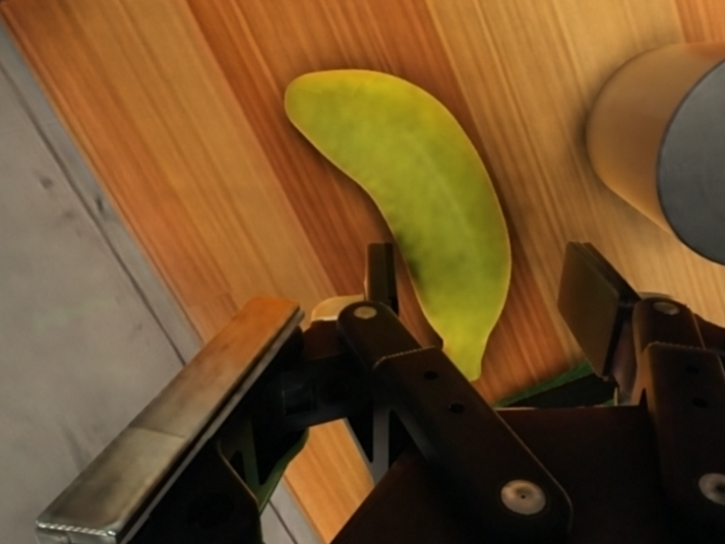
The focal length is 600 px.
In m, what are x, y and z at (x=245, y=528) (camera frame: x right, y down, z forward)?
(-0.014, 0.031, 0.074)

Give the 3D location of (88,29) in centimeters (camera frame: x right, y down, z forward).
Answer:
(-7.6, -6.7, 17.7)

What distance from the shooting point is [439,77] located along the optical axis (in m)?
0.169

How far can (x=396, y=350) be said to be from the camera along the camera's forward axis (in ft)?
0.354

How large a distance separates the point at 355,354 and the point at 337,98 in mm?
71

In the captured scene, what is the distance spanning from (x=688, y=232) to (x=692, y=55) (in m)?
0.037

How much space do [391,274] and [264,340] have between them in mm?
45

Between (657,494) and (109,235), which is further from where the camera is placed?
(109,235)

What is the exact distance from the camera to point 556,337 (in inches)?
7.46

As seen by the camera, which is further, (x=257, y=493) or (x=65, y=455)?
(x=65, y=455)

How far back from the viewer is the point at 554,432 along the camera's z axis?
0.091 metres

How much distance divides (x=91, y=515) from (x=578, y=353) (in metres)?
0.156

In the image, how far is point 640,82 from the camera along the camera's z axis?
0.442 ft

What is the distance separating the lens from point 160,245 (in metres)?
0.196

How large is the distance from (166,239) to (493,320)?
105 millimetres

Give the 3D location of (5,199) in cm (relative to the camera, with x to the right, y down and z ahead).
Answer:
(-8.7, -1.8, 15.7)

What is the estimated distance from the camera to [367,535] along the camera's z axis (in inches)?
2.95

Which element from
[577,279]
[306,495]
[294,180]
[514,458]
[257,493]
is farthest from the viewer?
[306,495]

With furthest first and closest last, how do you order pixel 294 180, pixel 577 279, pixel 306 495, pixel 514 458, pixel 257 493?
pixel 306 495
pixel 294 180
pixel 577 279
pixel 257 493
pixel 514 458

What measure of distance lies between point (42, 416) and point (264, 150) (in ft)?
0.297

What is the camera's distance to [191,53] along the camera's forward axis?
17.6cm

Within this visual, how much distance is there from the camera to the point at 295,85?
0.160 metres

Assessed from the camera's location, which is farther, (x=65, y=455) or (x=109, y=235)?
(x=109, y=235)
